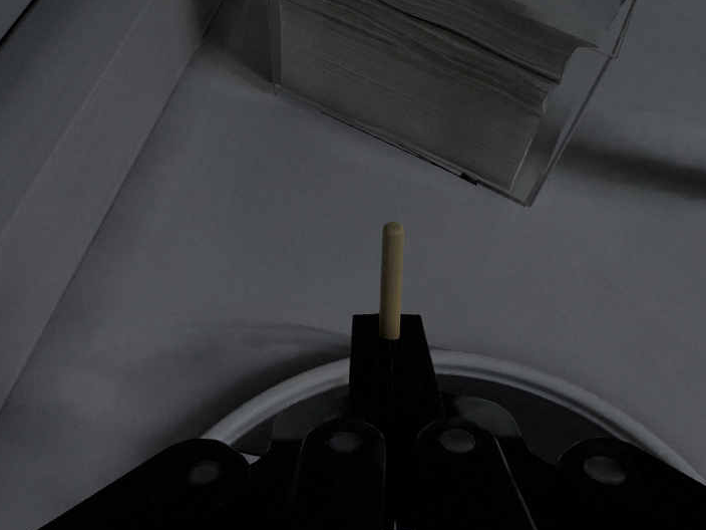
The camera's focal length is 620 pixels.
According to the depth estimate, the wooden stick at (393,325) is 4 inches from the camera.
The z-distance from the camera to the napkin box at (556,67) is 16 inches.
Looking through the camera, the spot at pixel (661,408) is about 18 inches away.
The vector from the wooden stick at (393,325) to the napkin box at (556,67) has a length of 14 inches.
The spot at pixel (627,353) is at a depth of 19 inches.
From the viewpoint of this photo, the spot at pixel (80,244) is 19 inches away.
